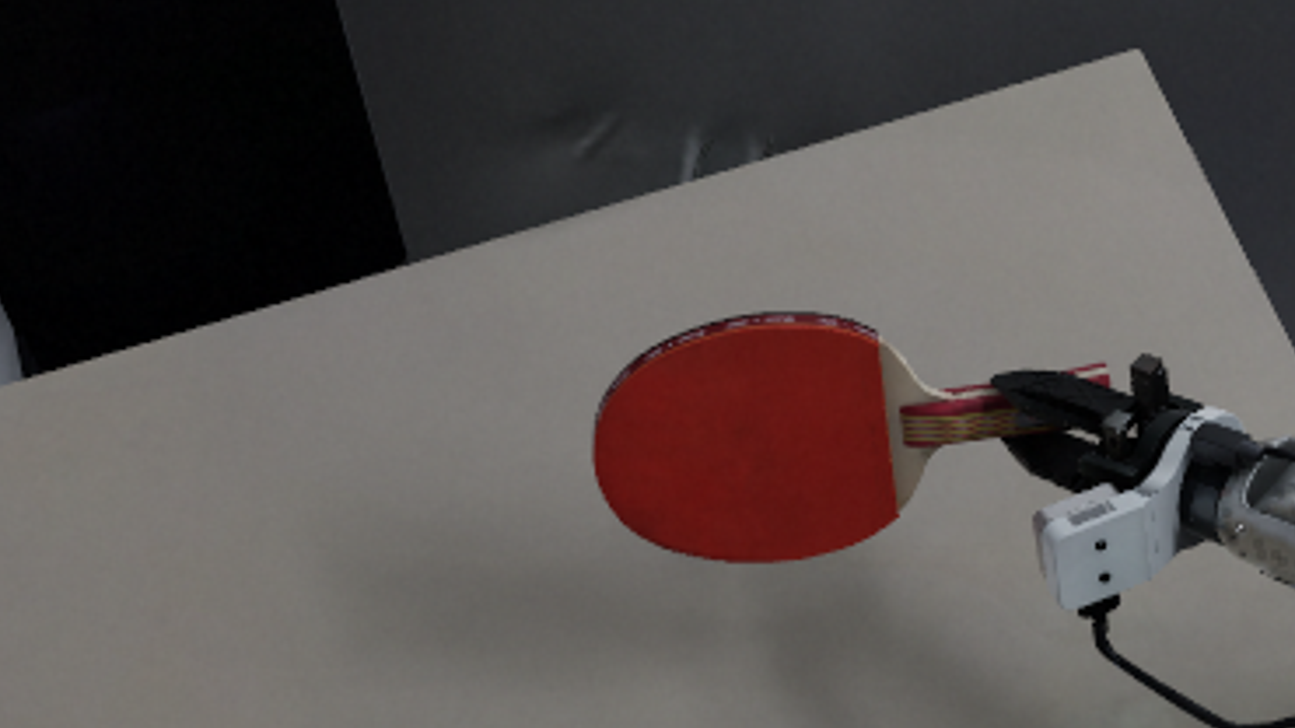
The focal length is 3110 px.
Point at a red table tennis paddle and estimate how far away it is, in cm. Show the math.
Position in the image: (764, 456)
Edges: (599, 480), (989, 382)
Size in the image = √((989 − 599)² + (480 − 382)²) = 402 px
Actual size ≈ 19.9 cm
Distance = focal length × actual size / size in the image = 3110 × 19.9 / 402 = 154.0 cm
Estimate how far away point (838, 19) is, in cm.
296.3
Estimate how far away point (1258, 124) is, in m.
2.79
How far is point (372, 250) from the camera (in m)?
2.88
